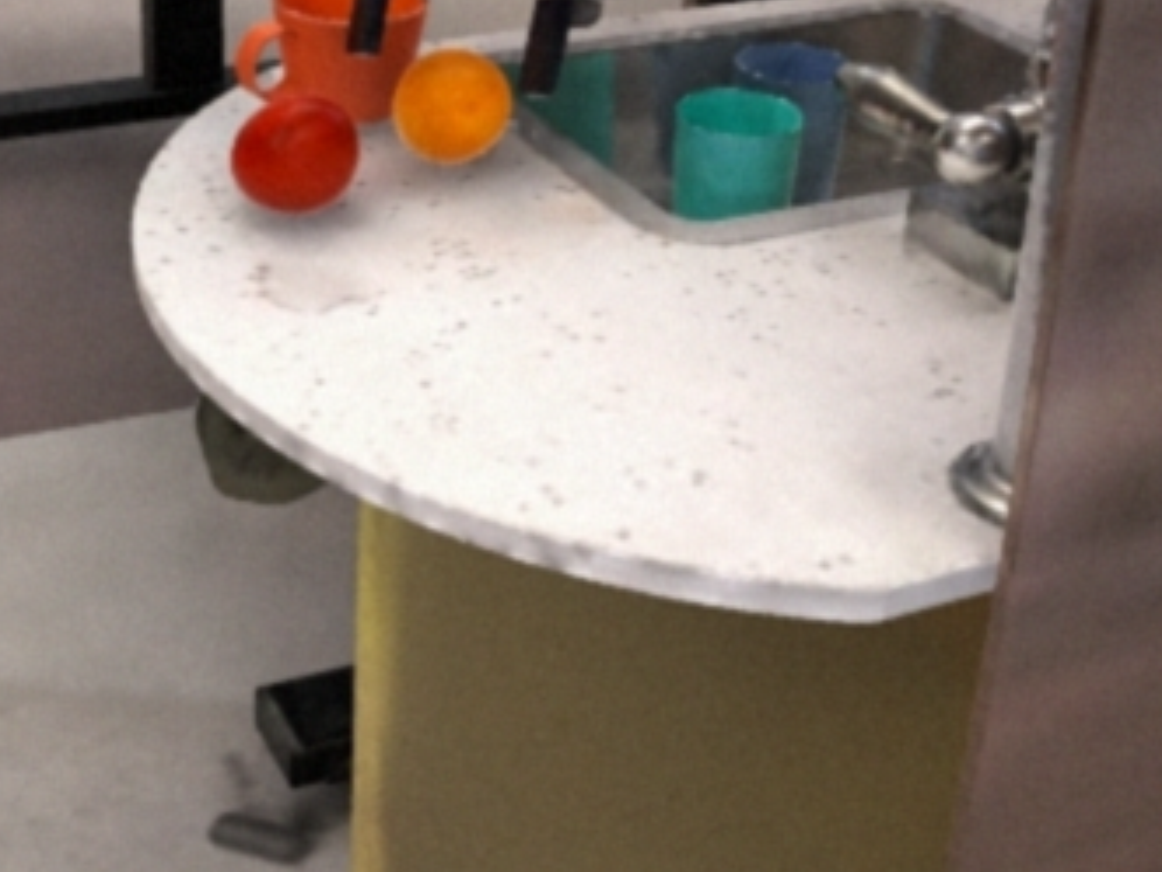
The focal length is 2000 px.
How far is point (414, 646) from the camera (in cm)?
87.5
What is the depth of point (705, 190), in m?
0.76
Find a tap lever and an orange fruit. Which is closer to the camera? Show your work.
Tap lever: at (960, 141), depth ≈ 61.8 cm
Orange fruit: at (449, 117), depth ≈ 68.8 cm
Compare the depths: 61.8 < 68.8
Closer to the camera: tap lever
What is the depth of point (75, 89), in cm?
211.1
